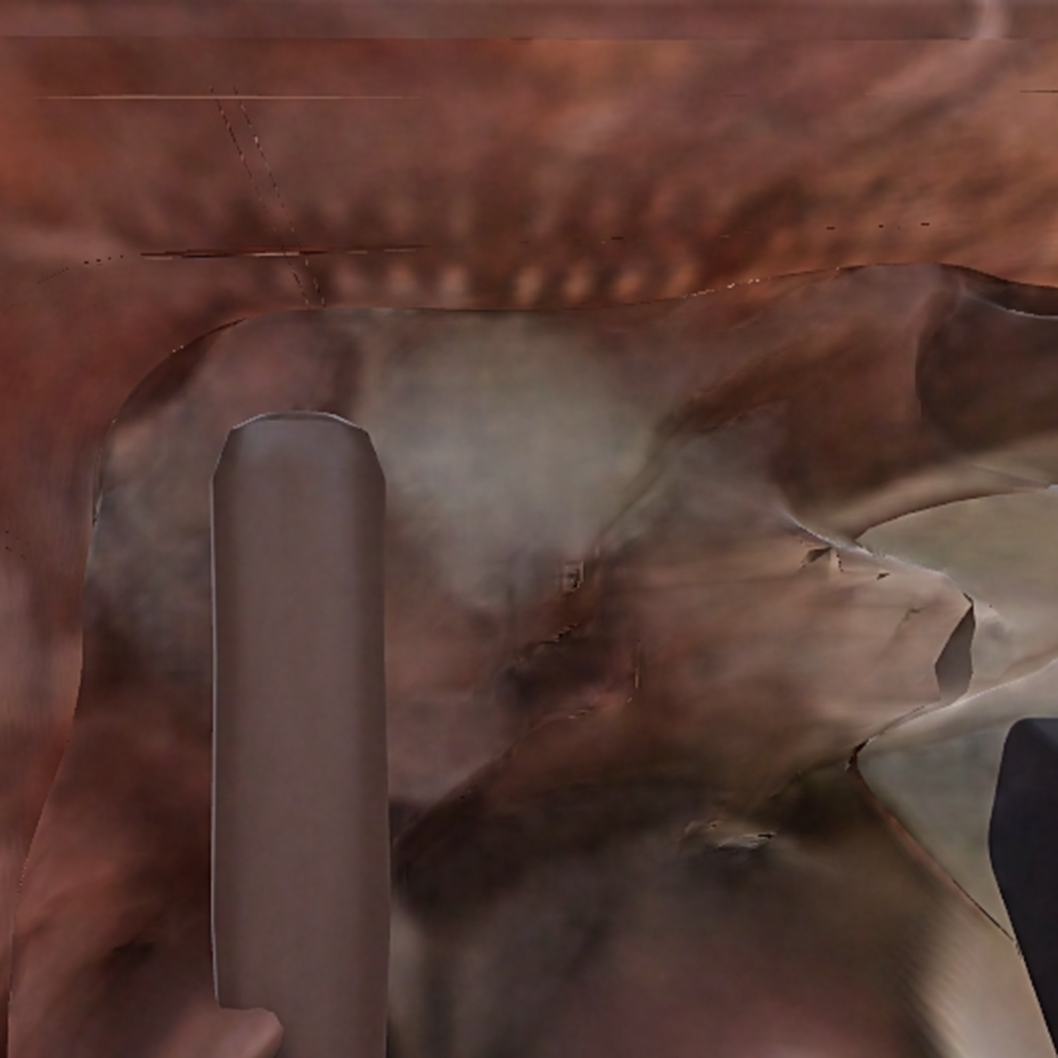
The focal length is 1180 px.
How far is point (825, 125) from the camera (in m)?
0.142
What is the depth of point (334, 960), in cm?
12.6
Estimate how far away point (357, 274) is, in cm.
17.5
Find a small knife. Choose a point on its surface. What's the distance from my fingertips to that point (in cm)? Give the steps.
Where the fingertips would meet: at (317, 795), depth ≈ 7.4 cm
Small knife: at (330, 562), depth ≈ 13.3 cm
Ahead = object depth - fingertip depth = 13.3 - 7.4 = 5.9 cm
Right of the fingertips ≈ -0.8 cm
Down from the fingertips ≈ -1.3 cm
Straight-line distance = sqrt(ahead^2 + right^2 + down^2) = sqrt(5.9^2 + (-0.8)^2 + (-1.3)^2) = 6.1 cm
